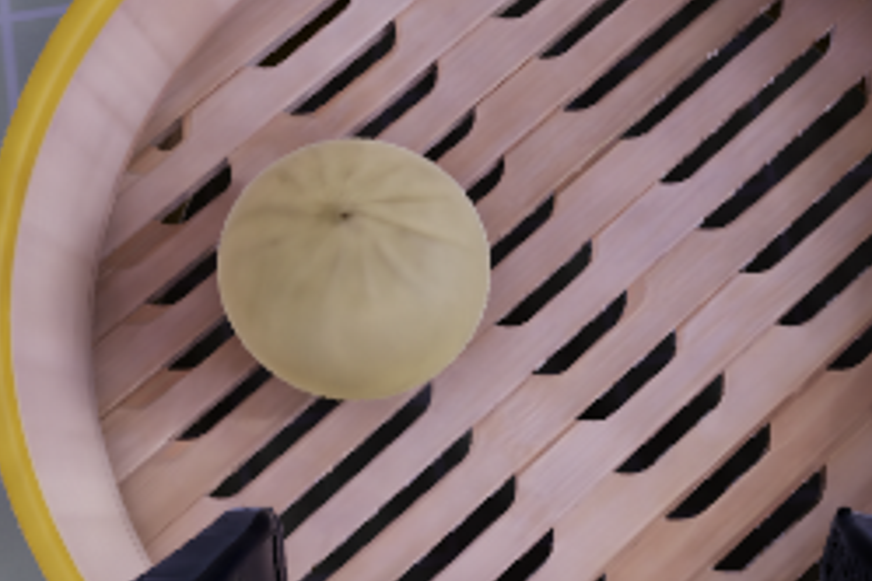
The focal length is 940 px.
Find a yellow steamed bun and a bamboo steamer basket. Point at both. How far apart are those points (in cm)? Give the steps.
Yellow steamed bun: at (309, 302), depth ≈ 17.2 cm
Bamboo steamer basket: at (89, 215), depth ≈ 20.3 cm
Difference across the image ≈ 5.9 cm
Depth difference = 20.3 - 17.2 = 3.1 cm
Straight-line distance = √(difference across the image² + depth difference²) = √(5.9² + 3.1²) = 6.7 cm
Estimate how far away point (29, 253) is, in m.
0.182
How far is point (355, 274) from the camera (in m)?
0.173
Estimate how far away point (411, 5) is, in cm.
22.0
